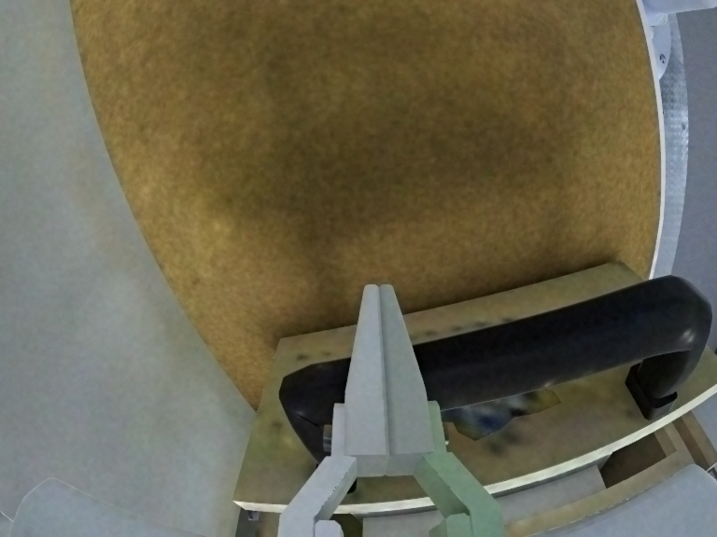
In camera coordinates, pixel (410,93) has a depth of 195 mm.
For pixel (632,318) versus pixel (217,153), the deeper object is pixel (217,153).
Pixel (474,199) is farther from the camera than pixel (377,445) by 159 mm.
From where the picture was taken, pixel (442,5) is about 162 mm away.
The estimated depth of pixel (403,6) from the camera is 165 mm.
